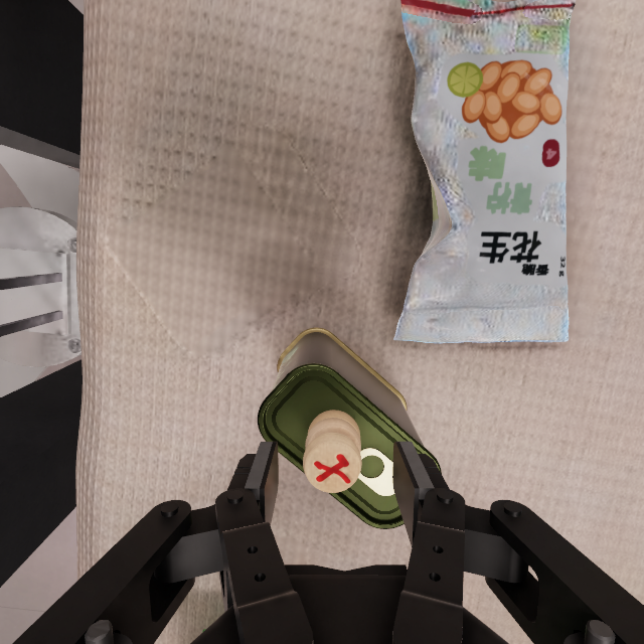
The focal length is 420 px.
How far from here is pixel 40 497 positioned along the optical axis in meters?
0.535

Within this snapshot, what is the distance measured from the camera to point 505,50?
0.233 m

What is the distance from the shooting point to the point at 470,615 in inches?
3.58

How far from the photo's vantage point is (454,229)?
22.1 centimetres

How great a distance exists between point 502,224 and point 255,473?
7.29 inches

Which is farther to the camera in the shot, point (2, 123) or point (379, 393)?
point (2, 123)

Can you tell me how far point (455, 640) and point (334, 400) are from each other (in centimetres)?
13.0

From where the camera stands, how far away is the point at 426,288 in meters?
0.242

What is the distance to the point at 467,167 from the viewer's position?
231mm

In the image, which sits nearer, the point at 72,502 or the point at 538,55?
the point at 538,55

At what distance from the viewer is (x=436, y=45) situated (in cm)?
22.4

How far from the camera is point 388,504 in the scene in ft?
0.696

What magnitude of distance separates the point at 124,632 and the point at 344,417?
11.5 cm

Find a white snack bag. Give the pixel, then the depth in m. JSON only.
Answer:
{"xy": [501, 210], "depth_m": 0.234}

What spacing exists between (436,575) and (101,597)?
2.95 inches

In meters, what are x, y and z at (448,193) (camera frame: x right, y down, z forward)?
(0.068, -0.069, 0.226)

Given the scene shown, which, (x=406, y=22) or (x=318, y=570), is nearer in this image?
(x=318, y=570)

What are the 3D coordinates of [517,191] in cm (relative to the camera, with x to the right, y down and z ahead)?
(11.2, -7.5, 24.0)
